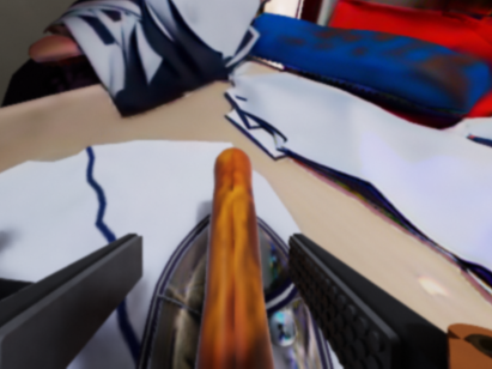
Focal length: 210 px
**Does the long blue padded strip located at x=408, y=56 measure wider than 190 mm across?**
No

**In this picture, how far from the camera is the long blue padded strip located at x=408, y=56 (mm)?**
374 mm

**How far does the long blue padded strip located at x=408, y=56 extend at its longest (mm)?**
512 mm

